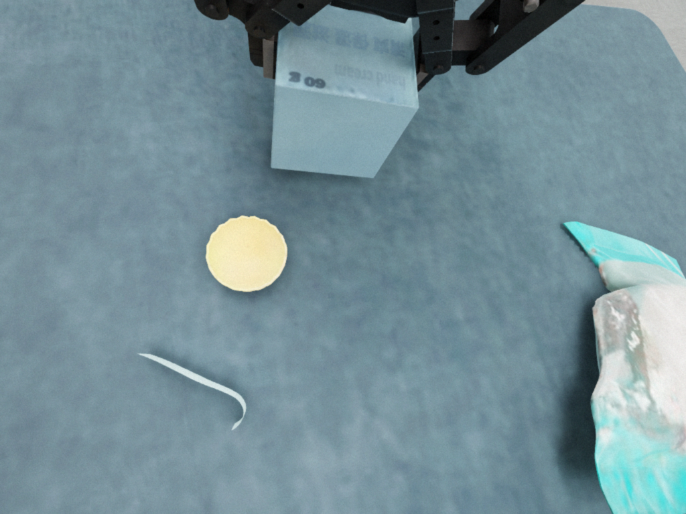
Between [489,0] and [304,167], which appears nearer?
[489,0]

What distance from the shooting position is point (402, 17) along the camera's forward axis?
0.126 metres

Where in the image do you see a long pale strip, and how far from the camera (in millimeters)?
(169, 363), 181 millimeters

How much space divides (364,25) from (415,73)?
0.035 meters

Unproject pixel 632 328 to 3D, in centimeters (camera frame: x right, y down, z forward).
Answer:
(20.4, 5.1, 22.6)

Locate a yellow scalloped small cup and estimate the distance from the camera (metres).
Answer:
(262,250), 0.215 metres

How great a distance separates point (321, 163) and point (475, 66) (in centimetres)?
9.5

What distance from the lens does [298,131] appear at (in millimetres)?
170

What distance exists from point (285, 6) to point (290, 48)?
0.032 m

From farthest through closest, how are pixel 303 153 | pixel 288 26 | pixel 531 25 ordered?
1. pixel 303 153
2. pixel 288 26
3. pixel 531 25

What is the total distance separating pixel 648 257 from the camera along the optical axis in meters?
0.285

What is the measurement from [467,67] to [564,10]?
4.3 cm

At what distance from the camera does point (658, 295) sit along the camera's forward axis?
0.776 feet

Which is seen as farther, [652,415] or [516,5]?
[652,415]

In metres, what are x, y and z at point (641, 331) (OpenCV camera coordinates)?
(0.209, 0.052, 0.224)

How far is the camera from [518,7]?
12.4 cm

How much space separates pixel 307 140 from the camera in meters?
0.177

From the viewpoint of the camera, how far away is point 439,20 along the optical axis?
0.385 ft

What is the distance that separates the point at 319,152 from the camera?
18.8 cm
